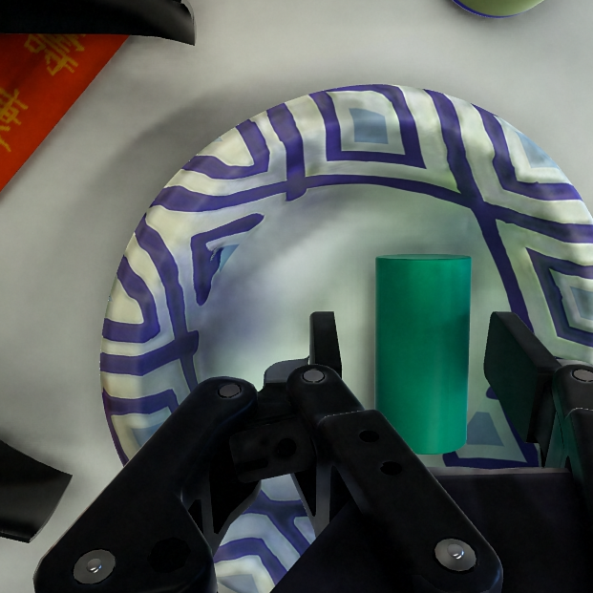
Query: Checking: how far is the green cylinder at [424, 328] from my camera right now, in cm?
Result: Around 16.2 cm.
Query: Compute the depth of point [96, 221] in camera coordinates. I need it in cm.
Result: Approximately 17.1 cm.
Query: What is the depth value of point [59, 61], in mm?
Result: Roughly 160 mm from the viewpoint.
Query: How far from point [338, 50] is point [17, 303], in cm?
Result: approx 12.8 cm
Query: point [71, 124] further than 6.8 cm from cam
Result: Yes.
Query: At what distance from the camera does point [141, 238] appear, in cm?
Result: Close to 13.8 cm.
